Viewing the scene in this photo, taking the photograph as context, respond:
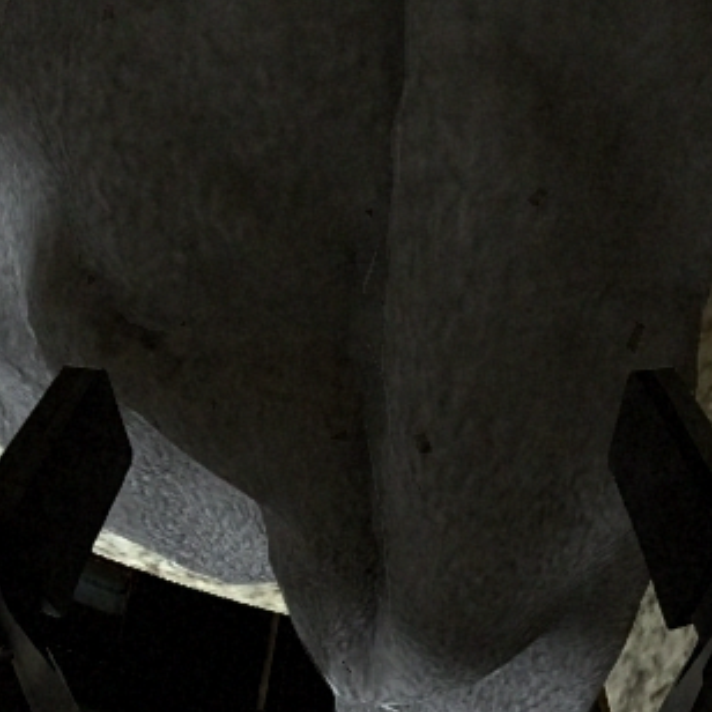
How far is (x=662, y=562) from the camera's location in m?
0.079

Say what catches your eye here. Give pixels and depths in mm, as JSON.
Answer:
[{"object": "grey towel", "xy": [426, 63], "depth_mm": 97}]

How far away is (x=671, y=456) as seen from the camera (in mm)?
78

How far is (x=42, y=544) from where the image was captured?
2.98 inches

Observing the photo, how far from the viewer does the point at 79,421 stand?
0.089 meters

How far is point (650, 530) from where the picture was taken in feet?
0.276
